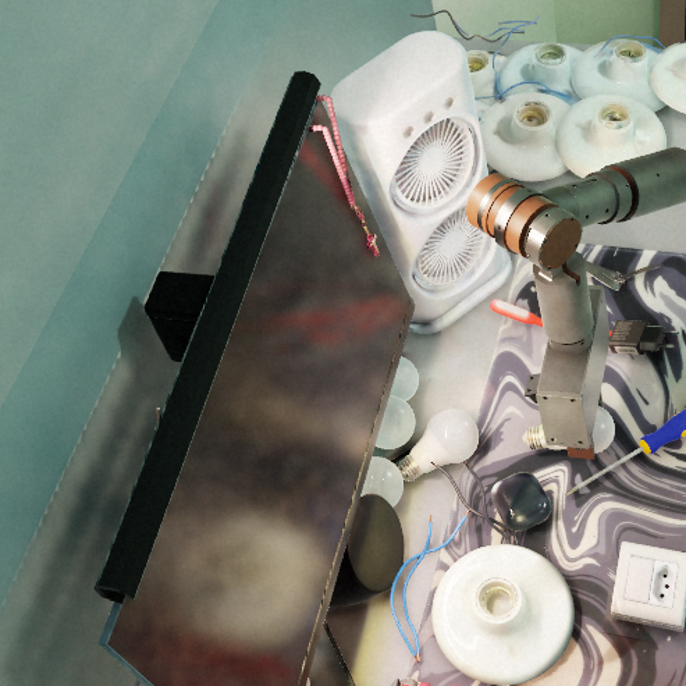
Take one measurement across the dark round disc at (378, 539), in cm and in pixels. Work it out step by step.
True size ~ 10.7 cm
Opposite edges: (360, 602), (389, 502)
Size in the image = sqrt((389 - 360)**2 + (602 - 502)**2) = 104 px
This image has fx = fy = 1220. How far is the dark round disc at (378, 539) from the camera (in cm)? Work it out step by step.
Depth = focal length * true size / size in the image = 1220 * 10.7 / 104 = 125.5 cm
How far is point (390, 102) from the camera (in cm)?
122.1
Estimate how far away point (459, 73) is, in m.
1.237
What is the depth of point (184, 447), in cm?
87.6
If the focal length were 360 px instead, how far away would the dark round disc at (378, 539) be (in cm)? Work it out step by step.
Depth = focal length * true size / size in the image = 360 * 10.7 / 104 = 37.0 cm
